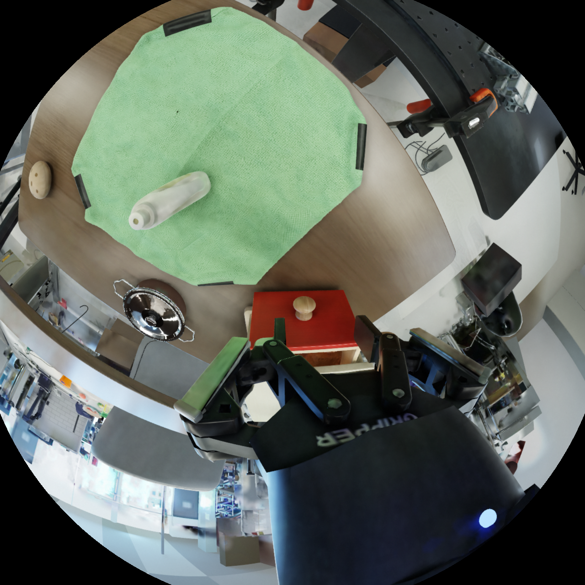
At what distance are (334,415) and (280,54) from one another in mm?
261

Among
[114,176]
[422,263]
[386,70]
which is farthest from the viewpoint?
[386,70]

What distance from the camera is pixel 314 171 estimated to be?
0.190 m

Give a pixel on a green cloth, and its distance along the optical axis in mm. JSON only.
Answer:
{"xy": [243, 93], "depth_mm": 136}

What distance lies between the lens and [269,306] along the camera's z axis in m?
0.246

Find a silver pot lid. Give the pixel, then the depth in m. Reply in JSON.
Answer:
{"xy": [143, 315], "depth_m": 0.252}

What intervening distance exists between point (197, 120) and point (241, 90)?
0.050 m

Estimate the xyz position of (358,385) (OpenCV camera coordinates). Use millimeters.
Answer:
(29, 40, 86)

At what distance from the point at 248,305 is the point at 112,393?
0.255m

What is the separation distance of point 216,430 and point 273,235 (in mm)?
202

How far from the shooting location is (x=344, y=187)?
0.658ft

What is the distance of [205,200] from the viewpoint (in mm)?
202

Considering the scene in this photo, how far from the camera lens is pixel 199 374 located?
646 millimetres

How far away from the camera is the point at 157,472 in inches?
11.98

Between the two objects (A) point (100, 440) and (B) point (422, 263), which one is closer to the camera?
(B) point (422, 263)

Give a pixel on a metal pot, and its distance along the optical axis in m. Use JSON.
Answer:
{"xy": [156, 286], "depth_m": 0.243}

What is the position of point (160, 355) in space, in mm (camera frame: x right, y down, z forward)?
(-476, 228, 665)

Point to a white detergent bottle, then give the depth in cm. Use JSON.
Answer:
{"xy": [170, 203], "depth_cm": 13.0}

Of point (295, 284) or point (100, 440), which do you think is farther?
point (100, 440)

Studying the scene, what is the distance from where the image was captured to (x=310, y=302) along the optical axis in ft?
0.727

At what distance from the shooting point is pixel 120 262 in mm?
234
